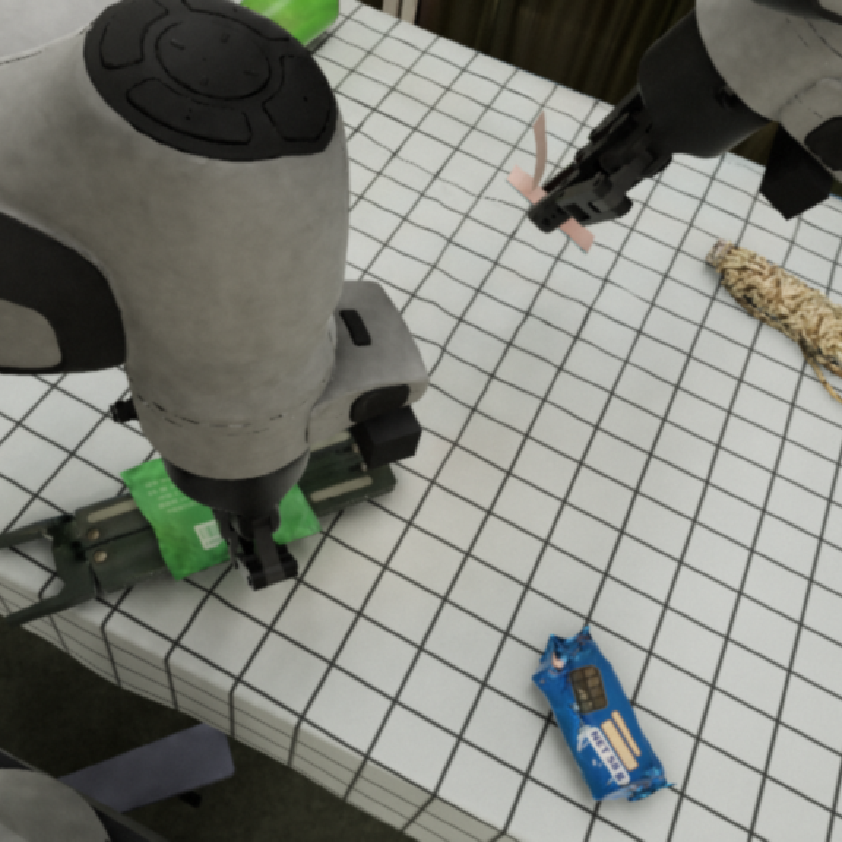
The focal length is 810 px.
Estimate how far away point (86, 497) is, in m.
0.553
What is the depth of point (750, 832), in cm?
50.1
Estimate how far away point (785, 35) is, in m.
0.381
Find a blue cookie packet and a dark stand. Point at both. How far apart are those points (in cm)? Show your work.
Blue cookie packet: pixel (569, 673), depth ≈ 50.0 cm
Dark stand: pixel (133, 547), depth ≈ 52.5 cm
Offset in the image plane ≈ 28.9 cm
Depth offset = 52.5 − 50.0 = 2.5 cm
Total distance = √(offset in the image plane² + depth offset²) = √(28.9² + 2.5²) = 29.0 cm
